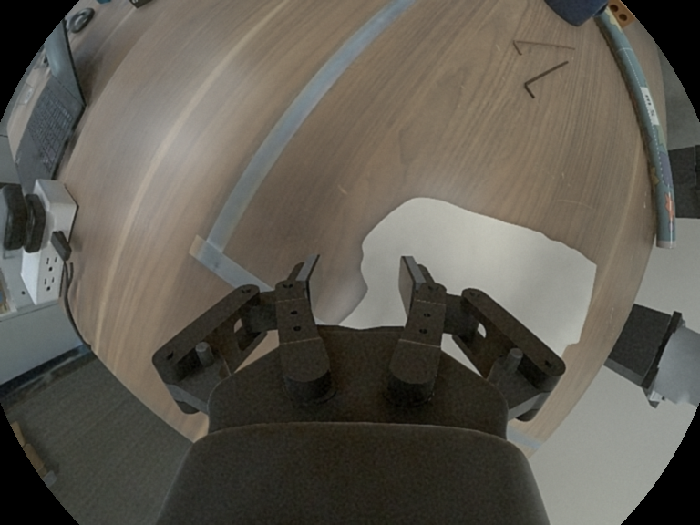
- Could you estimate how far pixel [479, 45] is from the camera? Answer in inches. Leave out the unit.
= 6.6
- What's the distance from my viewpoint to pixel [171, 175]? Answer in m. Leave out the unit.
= 0.179
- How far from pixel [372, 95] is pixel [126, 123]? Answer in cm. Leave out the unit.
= 25.0
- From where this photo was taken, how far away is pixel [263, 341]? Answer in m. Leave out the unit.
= 0.197
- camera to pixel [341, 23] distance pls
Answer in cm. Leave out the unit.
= 16.5
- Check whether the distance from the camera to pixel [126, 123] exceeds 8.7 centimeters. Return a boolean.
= True
